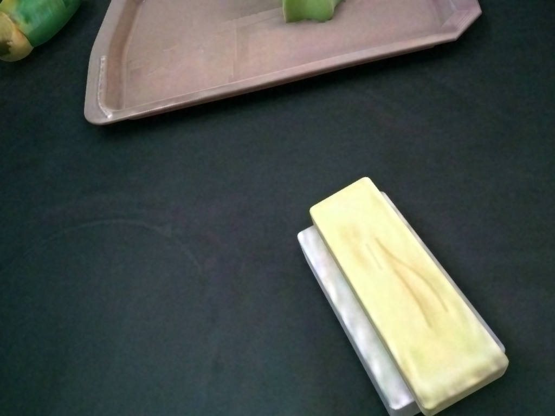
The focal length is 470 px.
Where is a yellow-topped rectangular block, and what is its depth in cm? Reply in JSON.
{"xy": [414, 302], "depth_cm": 13.4}
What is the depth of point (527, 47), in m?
0.224
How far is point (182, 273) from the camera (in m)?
0.197
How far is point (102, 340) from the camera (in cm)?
18.8
